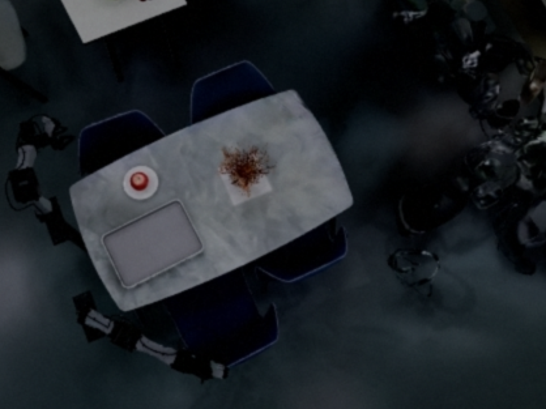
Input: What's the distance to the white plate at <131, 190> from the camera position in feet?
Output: 9.9
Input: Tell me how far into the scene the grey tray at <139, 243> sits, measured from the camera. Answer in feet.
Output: 9.7
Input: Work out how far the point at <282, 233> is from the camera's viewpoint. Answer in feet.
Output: 9.9
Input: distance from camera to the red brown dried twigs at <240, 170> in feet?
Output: 9.7
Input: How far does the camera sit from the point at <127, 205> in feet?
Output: 9.8
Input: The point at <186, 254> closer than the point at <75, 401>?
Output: yes
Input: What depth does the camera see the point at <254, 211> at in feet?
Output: 9.9
